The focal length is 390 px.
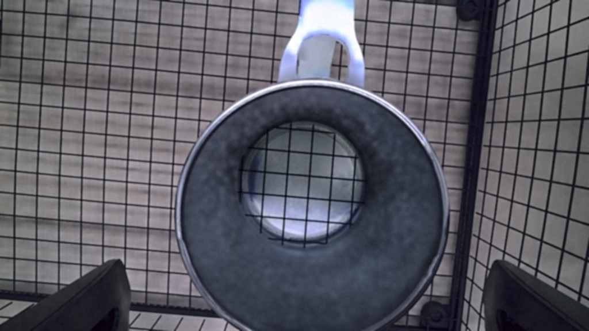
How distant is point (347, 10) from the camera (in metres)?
0.131

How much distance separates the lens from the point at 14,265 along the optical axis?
0.225 m

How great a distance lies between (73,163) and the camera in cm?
23.1

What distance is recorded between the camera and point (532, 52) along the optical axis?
0.228 meters

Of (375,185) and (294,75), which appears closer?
(294,75)

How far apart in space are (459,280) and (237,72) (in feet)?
0.581

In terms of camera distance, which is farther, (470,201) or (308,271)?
(470,201)

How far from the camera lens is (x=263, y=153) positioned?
0.729ft

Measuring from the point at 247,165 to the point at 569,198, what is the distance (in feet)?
0.626

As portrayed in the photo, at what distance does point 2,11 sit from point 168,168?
0.125 m

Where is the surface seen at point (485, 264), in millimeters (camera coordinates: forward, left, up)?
(236, -115, -59)

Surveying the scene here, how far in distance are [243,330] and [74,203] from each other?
0.524ft

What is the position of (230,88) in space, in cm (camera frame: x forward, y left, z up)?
(22.8, 3.7, 4.5)

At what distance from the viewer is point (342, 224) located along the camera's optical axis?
0.224 meters

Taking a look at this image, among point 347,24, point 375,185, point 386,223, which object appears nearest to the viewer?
point 347,24

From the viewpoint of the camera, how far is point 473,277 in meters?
0.220

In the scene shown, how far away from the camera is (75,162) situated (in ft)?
0.758
